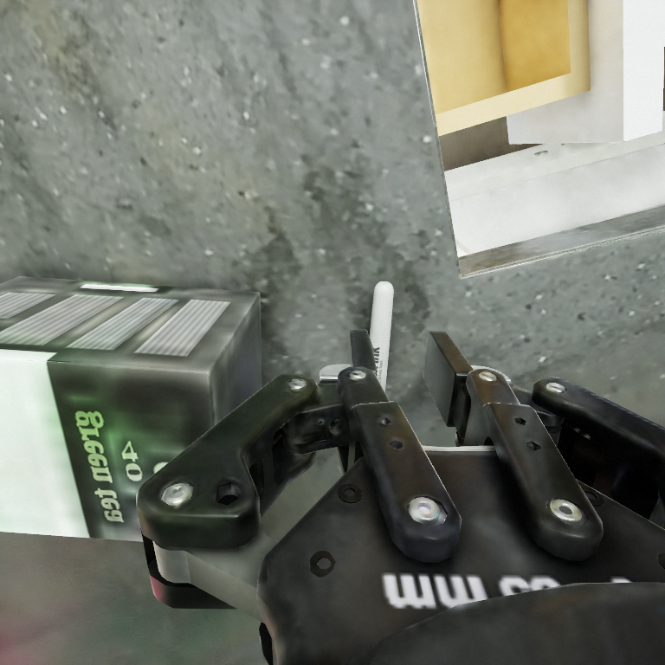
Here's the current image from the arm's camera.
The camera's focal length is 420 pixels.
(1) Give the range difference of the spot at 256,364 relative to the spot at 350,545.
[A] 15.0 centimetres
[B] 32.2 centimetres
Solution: A
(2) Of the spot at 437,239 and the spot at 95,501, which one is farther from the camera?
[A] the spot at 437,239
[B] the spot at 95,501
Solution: A
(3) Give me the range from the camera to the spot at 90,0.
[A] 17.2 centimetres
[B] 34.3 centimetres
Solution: A
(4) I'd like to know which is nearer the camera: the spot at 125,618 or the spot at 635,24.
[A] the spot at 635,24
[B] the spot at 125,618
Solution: A
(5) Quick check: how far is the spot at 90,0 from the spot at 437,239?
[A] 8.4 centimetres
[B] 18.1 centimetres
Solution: B
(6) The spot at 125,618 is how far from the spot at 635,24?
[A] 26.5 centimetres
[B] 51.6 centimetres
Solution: B
